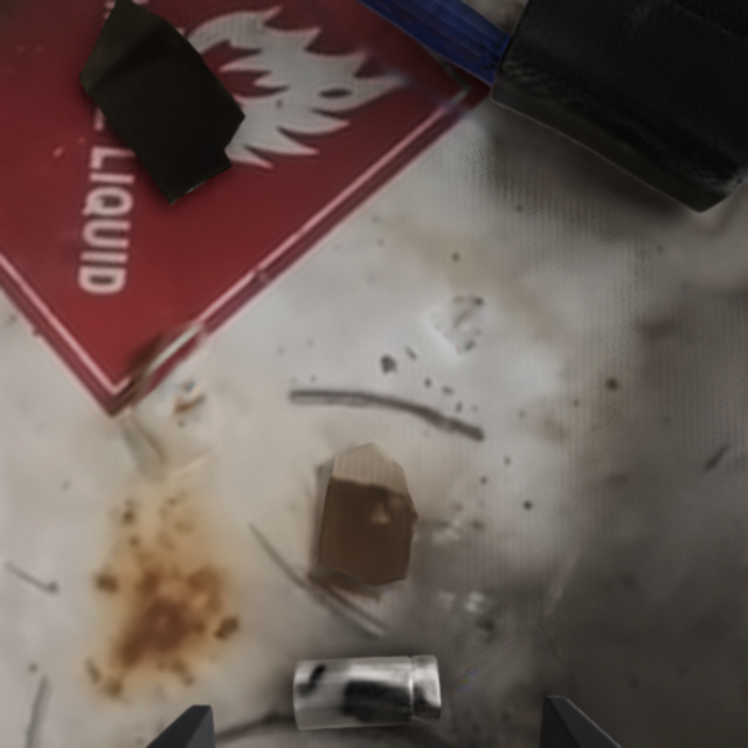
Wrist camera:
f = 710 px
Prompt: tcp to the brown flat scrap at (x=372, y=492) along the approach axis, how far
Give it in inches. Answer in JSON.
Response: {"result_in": 1.2}

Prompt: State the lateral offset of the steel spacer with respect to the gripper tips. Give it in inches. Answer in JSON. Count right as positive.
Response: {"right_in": -0.2}

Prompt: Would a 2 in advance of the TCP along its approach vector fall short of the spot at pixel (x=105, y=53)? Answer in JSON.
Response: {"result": true}

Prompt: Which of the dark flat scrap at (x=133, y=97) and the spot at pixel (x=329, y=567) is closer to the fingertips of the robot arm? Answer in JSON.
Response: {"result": "spot at pixel (x=329, y=567)"}

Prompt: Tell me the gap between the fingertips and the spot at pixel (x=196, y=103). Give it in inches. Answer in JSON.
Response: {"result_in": 4.4}

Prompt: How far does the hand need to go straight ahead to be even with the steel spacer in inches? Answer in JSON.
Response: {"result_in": 0.4}

